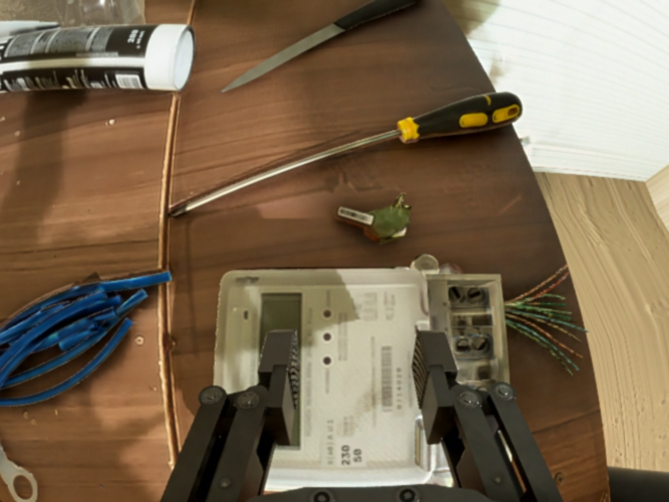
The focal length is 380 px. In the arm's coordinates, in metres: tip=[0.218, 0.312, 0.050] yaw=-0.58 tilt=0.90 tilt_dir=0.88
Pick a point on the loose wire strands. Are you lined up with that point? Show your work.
Loose wire strands: at (509, 306)
Where the gripper would land if it went straight down: (341, 356)
Offset right in the image: about 0.094 m
Offset up in the image: about 0.028 m
Image right, in the arm's axes = (cos(yaw), sin(yaw)) = (cos(-0.58), sin(-0.58)) = (0.836, -0.548)
Image up, in the arm's axes = (-sin(yaw), cos(yaw)) = (0.548, 0.836)
Move = offset right * image right + offset up * image up = 0.094 * (0.836, -0.548) + 0.028 * (0.548, 0.836) = (0.094, -0.028) m
Goal = tip + move = (0.218, 0.312) + (0.094, -0.028) = (0.312, 0.284) m
Distance to move = sqrt(0.094^2 + (-0.028)^2) = 0.098 m
Lined up (within 0.02 m)? 0.098 >= 0.02, so no
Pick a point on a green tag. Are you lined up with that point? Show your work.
Green tag: at (385, 217)
Where the gripper would land if it went straight down: (341, 356)
Offset right in the image: about 0.028 m
Offset up in the image: about 0.074 m
Image right, in the arm's axes = (cos(yaw), sin(yaw)) = (cos(-0.58), sin(-0.58)) = (0.836, -0.548)
Image up, in the arm's axes = (-sin(yaw), cos(yaw)) = (0.548, 0.836)
Move = offset right * image right + offset up * image up = 0.028 * (0.836, -0.548) + 0.074 * (0.548, 0.836) = (0.064, 0.047) m
Goal = tip + move = (0.218, 0.312) + (0.064, 0.047) = (0.282, 0.359) m
Distance to move = sqrt(0.064^2 + 0.047^2) = 0.079 m
Lined up (within 0.02 m)? 0.079 >= 0.02, so no
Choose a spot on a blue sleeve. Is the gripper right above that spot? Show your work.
Blue sleeve: at (166, 276)
Where the gripper would land if it went straight down: (341, 356)
Offset right in the image: about -0.091 m
Offset up in the image: about 0.046 m
Image right, in the arm's axes = (cos(yaw), sin(yaw)) = (cos(-0.58), sin(-0.58)) = (0.836, -0.548)
Image up, in the arm's axes = (-sin(yaw), cos(yaw)) = (0.548, 0.836)
Move = offset right * image right + offset up * image up = -0.091 * (0.836, -0.548) + 0.046 * (0.548, 0.836) = (-0.051, 0.088) m
Goal = tip + move = (0.218, 0.312) + (-0.051, 0.088) = (0.167, 0.400) m
Distance to move = sqrt((-0.051)^2 + 0.088^2) = 0.102 m
Lined up (within 0.02 m)? 0.102 >= 0.02, so no
